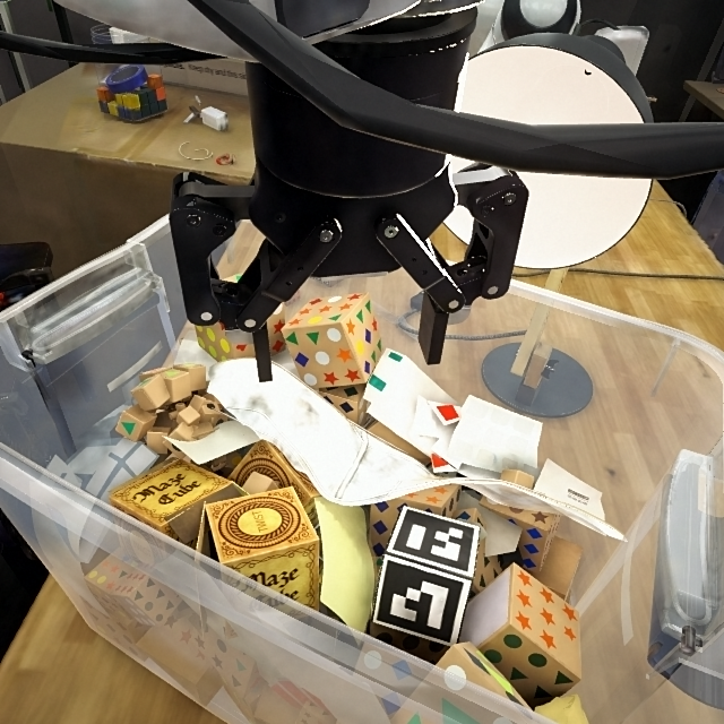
Q: Need depth of pixel (217, 510) from the camera. Give it in centimetres.
A: 35.9 cm.
Q: Please compute the straight-line distance between pixel (291, 97) and the tan patterned cube at (330, 345). Give it in centimetres.
A: 27.6 cm.
Q: In this picture, how far from the camera is the tan patterned cube at (330, 345) (centimetres)?
A: 43.6 cm.
